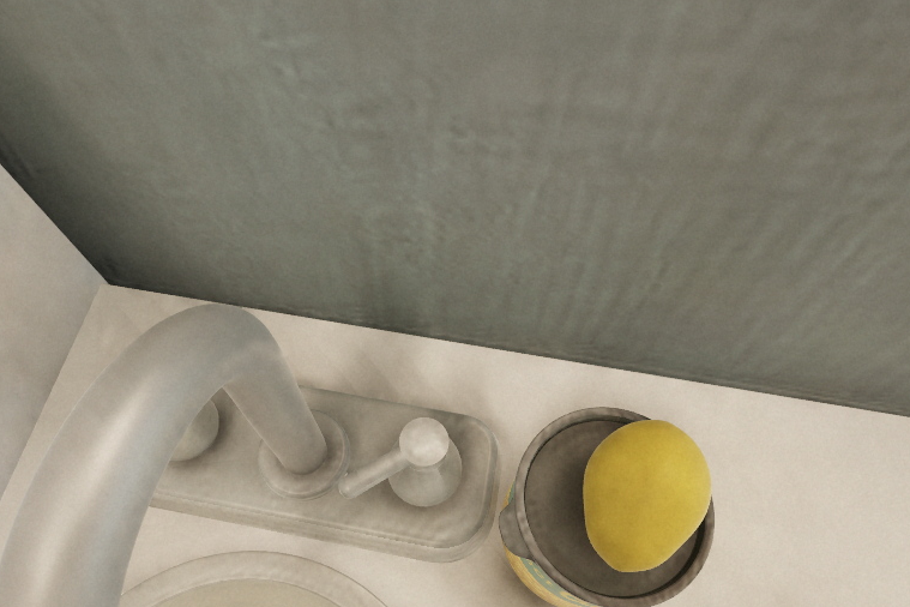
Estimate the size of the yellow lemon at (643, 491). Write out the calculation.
Actual size ≈ 4.2 cm
Opposite edges: (591, 544), (694, 441)
Size in pixels = √((694 - 591)² + (544 - 441)²) = 146 px
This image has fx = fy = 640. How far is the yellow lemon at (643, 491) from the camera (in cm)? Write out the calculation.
Distance = focal length · actual size / size in pixels = 640 · 4.2 / 146 = 18.4 cm
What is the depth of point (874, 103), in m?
0.146
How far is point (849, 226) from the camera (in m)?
0.183
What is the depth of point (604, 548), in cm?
18.2
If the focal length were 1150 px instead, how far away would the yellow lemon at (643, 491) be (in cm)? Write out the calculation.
Distance = focal length · actual size / size in pixels = 1150 · 4.2 / 146 = 33.1 cm
